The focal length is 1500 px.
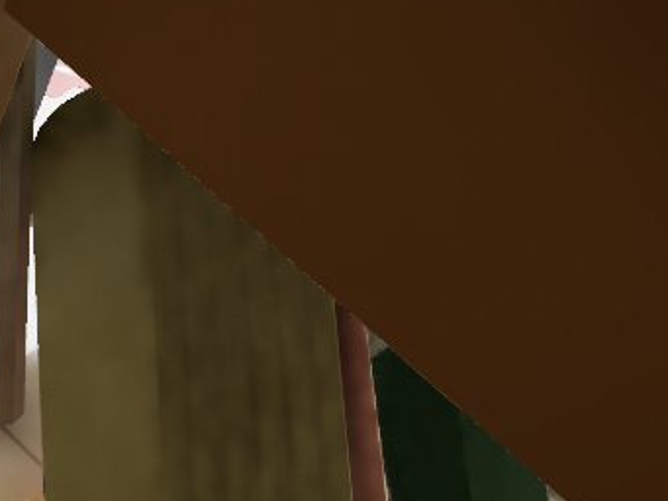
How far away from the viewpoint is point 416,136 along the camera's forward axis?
0.525 m

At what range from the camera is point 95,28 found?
1.937 feet

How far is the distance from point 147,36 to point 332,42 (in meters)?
0.084

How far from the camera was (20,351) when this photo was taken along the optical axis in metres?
0.807

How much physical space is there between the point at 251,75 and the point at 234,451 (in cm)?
24.0

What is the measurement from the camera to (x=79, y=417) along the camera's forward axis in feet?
2.316

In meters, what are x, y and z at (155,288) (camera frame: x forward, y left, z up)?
(0.693, 0.083, -0.018)

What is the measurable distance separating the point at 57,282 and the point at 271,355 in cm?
11.8

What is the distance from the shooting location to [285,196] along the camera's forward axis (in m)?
0.565

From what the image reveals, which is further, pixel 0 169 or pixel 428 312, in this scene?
pixel 0 169

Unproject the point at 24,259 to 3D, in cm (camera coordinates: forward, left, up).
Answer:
(76.6, 15.9, -0.4)

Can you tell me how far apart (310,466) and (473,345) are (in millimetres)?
263

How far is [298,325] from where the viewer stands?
2.559ft

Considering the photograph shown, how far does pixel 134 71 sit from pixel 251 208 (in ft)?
0.235

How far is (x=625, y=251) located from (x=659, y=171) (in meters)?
0.030

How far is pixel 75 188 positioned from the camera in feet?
2.312

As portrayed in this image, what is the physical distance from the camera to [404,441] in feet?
2.941

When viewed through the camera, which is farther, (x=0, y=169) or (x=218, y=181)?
(x=0, y=169)

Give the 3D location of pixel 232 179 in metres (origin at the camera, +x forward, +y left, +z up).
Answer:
(0.576, 0.039, 0.027)

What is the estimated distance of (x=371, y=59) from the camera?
52.6cm
